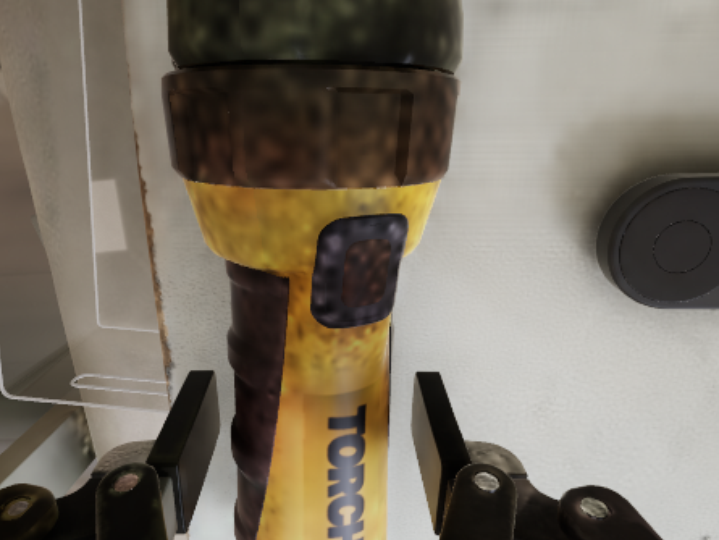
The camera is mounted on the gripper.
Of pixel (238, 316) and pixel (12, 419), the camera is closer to pixel (238, 316).
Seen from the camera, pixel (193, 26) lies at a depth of three inches.
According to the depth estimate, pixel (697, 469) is seven inches from the camera.
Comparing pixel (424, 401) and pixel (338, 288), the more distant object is pixel (424, 401).
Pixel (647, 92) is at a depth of six inches.
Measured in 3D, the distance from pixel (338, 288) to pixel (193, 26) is two inches.
